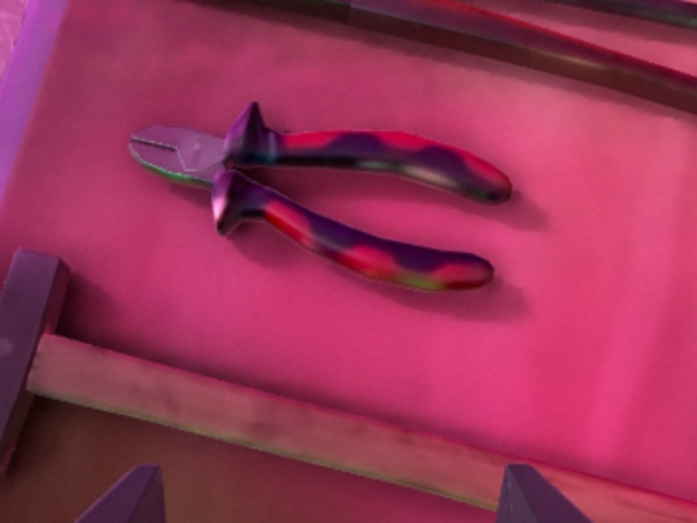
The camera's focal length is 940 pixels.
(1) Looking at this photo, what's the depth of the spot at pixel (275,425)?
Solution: 334 millimetres
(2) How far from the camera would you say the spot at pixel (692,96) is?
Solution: 375 millimetres
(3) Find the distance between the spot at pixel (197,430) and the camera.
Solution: 335 millimetres
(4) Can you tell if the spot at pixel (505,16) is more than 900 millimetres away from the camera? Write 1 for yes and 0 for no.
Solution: 0
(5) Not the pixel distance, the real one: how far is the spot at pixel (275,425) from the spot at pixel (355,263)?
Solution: 67 millimetres
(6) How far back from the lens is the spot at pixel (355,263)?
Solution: 352 millimetres
